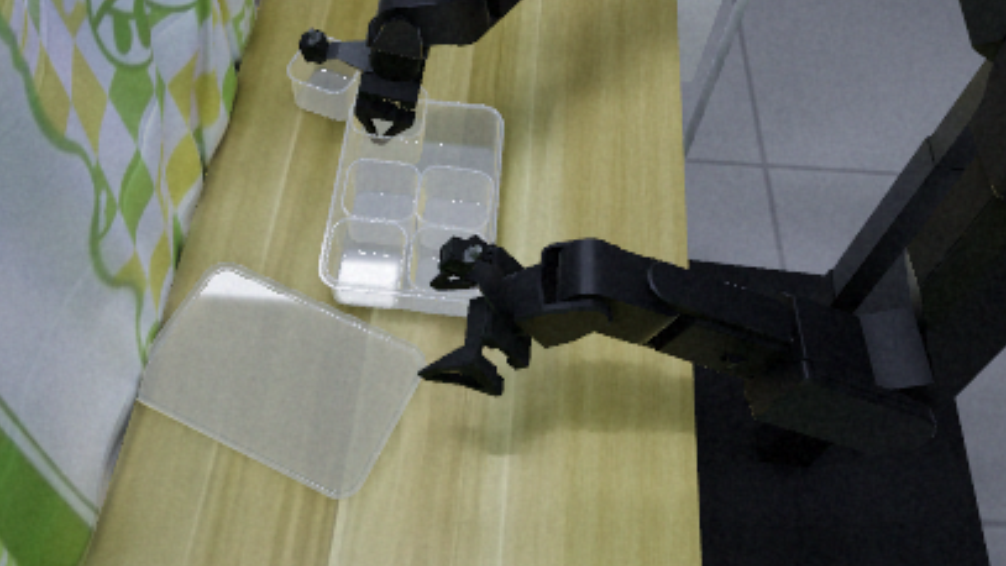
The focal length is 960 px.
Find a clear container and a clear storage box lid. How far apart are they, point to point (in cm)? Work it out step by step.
Clear container: pixel (376, 194), depth: about 118.6 cm
Clear storage box lid: pixel (226, 384), depth: about 103.5 cm
Difference across the image: about 26.0 cm
Depth difference = 118.6 - 103.5 = 15.1 cm
Total distance = sqrt(difference across the image^2 + depth difference^2) = sqrt(26.0^2 + 15.1^2) = 30.1 cm
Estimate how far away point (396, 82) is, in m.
1.057
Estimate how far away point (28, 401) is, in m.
0.808
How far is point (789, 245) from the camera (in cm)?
207.6
